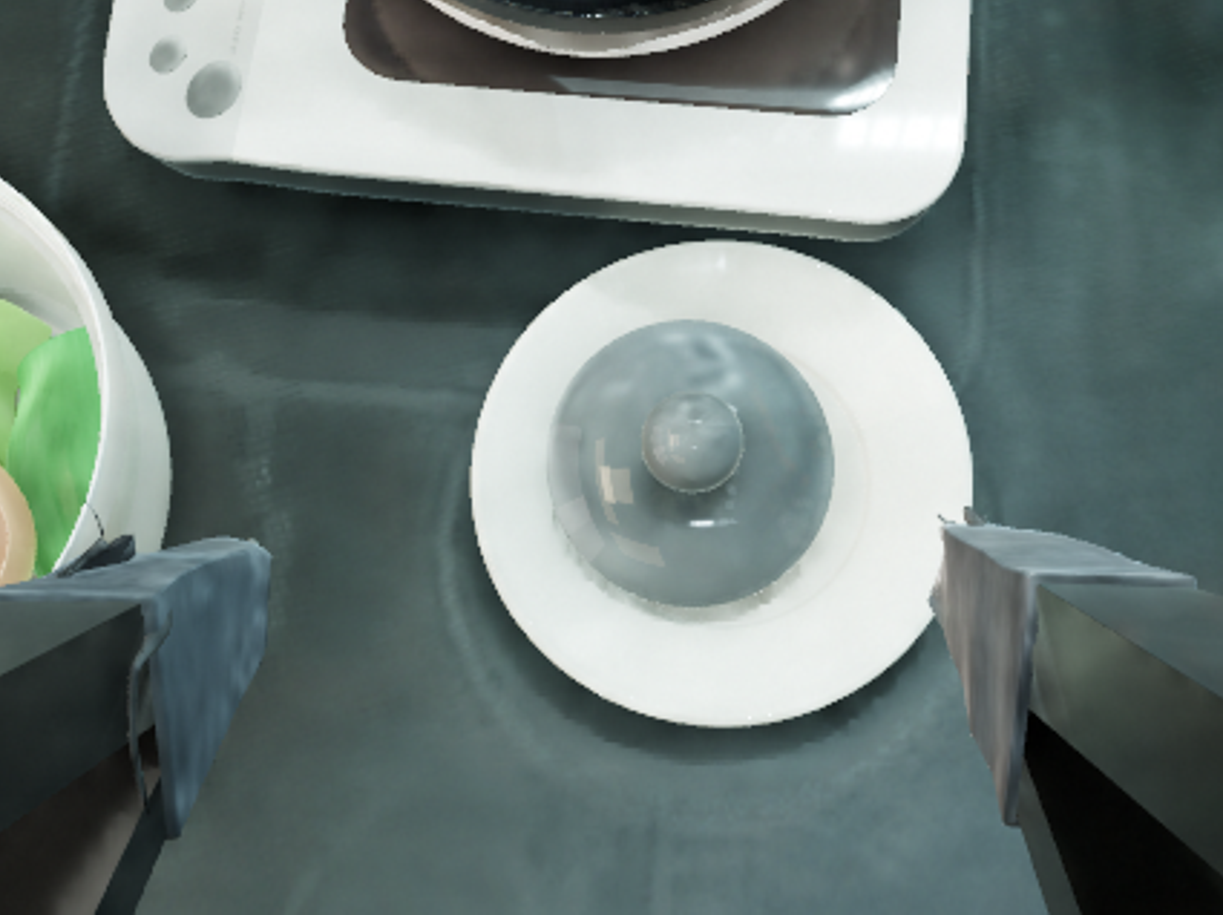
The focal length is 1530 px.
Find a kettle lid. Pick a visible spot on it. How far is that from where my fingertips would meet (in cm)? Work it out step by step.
Where the fingertips would meet: pixel (604, 528), depth ≈ 15.1 cm
Kettle lid: pixel (712, 453), depth ≈ 28.5 cm
Ahead = object depth - fingertip depth = 28.5 - 15.1 = 13.4 cm
Right of the fingertips ≈ 1.5 cm
Down from the fingertips ≈ -0.2 cm
Distance = √(ahead² + right² + down²) = √(13.4² + 1.5² + (-0.2)²) = 13.5 cm
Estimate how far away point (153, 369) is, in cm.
32.5
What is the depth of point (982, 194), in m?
0.34
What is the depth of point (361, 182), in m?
0.31
